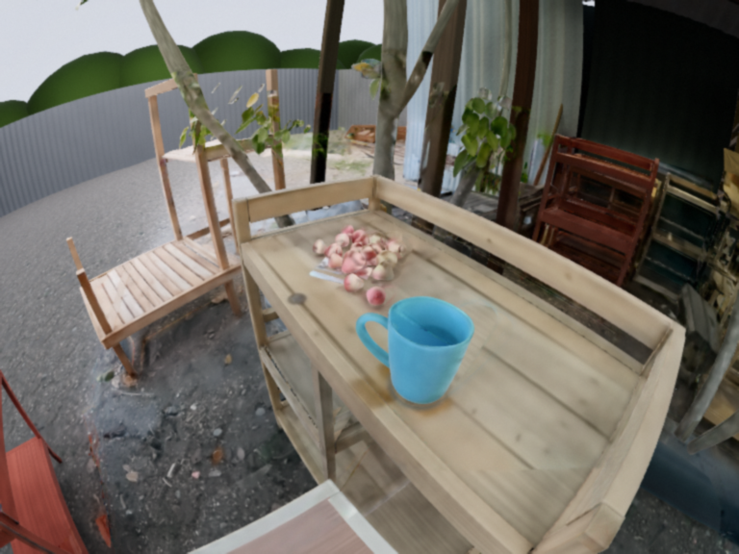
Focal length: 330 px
I'd like the distance from the camera to the slatted wooden furniture at x=129, y=304. I need it in centimetres. Say it as you would aloud.
One hundred twenty-five centimetres.

Estimate depth: point x=364, y=278. I need it in centimetres. Say it as you would aloud.
Sixty centimetres.

If you measured straight from the slatted wooden furniture at x=129, y=304 to the blue mug at x=430, y=348 with a ruler, what would you get in centimetres? Say it as you would aloud.
One hundred fifty-three centimetres.

Say the depth of the blue mug at x=430, y=348. I need it in centimetres. Say it as you would aloud.
Thirty centimetres.

Work out how far point x=488, y=368 is from point x=407, y=206. I need it in centimetres. Say it as you would aloud.
Forty-eight centimetres.

If I'm looking through this camera, how far away is point x=407, y=206 in centimetres? Say it as you would aloud.
Seventy-eight centimetres.

Between point x=354, y=426 and point x=623, y=482, what's the distance in centimetres? Say it as you would aloud.
Fifty-nine centimetres.

